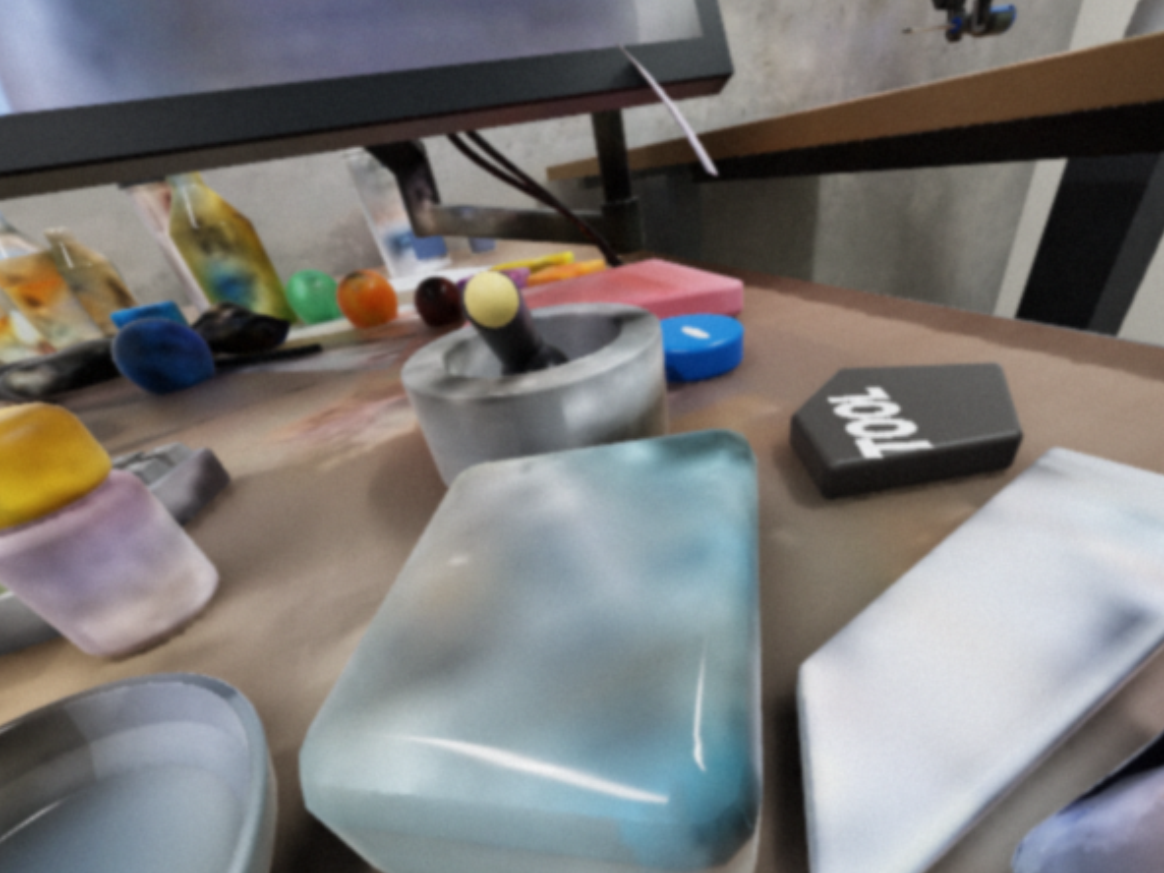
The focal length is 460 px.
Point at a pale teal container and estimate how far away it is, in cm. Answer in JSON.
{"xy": [500, 687], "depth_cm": 7.2}
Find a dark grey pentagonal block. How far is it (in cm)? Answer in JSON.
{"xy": [907, 427], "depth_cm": 15.8}
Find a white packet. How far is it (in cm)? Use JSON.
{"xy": [883, 700], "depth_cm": 8.9}
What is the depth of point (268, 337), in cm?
45.6
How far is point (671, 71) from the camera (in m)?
0.27
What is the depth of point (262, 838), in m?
0.08
